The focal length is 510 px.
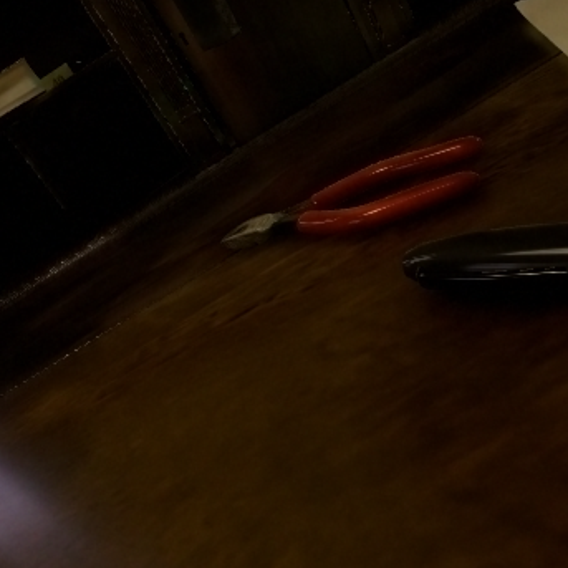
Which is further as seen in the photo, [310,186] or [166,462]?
[310,186]

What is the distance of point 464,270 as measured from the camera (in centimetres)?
13.7

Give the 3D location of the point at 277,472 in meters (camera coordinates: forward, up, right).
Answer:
(0.132, -0.048, -0.002)

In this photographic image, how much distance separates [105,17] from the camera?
41.9cm

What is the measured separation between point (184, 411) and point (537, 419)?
4.29 inches

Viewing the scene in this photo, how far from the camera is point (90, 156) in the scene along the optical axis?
64.9cm

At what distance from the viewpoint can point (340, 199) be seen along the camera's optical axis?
0.787ft

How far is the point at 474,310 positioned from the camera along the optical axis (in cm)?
14.3

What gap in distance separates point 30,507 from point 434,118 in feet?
0.840

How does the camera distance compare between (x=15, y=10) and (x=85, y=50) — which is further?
(x=85, y=50)

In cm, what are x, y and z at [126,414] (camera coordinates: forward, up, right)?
(19.1, -4.9, -5.9)

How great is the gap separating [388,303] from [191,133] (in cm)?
35.4

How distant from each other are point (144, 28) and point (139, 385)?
1.147 feet

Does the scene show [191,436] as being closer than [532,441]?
No

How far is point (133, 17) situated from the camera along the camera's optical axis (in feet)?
1.385

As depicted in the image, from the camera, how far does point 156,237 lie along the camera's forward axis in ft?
1.252

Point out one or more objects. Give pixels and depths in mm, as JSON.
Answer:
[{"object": "red pliers", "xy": [269, 224], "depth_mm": 247}]

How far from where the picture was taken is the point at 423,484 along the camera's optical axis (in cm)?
11.0
